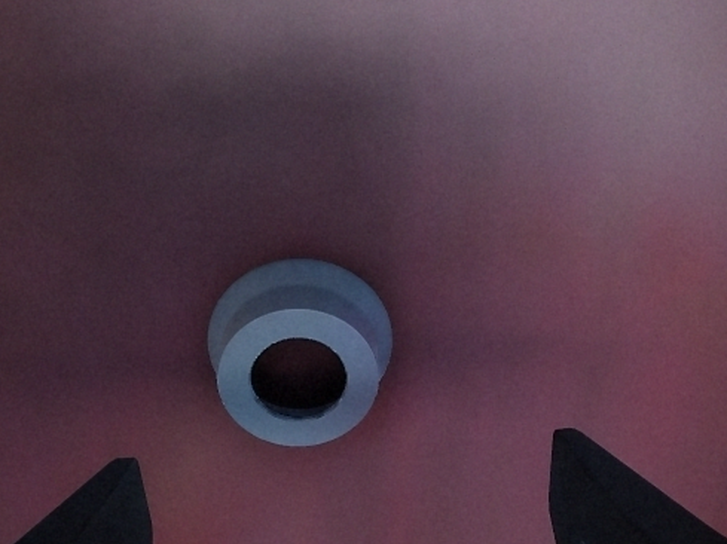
**Question:** What depth does the camera see the gray ring coupler near x=238, y=323 at in m? Reply in plain English.
**Answer:** I'd estimate 0.163 m.

**Question:** The point at x=656, y=37 from the gray ring coupler near x=238, y=323, distance in m? Reply in plain English.
**Answer:** Approximately 0.094 m.

**Question:** What's the distance to the point at x=66, y=88 from the camera position in m? Reply in plain English.
**Answer:** Estimated at 0.154 m.

**Question:** From where this photo was taken, how far away is the point at x=656, y=37 in m? Reply in plain English.
**Answer:** I'd estimate 0.154 m.

**Question:** Checking: how far is the point at x=506, y=234 from my camera right now in m? Reply in plain English.
**Answer:** Approximately 0.170 m.

**Question:** What distance separates the point at x=48, y=31 from the camera in m? Reply in plain English.
**Answer:** I'd say 0.150 m.

**Question:** Not the pixel distance, the real one: how far is the point at x=506, y=234 from the point at x=86, y=321 in m? Reply in plain English.
**Answer:** Around 0.087 m.

**Question:** From this vantage point, how far off is the point at x=110, y=170 in m? Reply in plain English.
**Answer:** 0.161 m from the camera.

